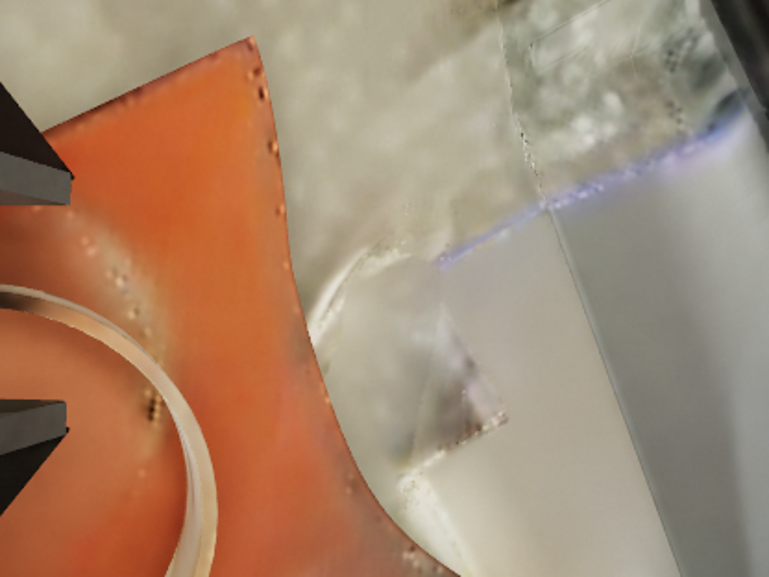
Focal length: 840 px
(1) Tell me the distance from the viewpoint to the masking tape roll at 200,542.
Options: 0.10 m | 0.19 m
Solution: 0.19 m
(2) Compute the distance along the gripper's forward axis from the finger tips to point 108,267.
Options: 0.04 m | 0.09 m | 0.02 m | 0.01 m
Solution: 0.04 m
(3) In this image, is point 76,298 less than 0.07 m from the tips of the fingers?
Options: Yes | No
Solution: Yes
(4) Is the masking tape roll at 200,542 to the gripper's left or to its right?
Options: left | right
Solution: right
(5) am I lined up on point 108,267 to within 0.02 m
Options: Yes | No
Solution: Yes
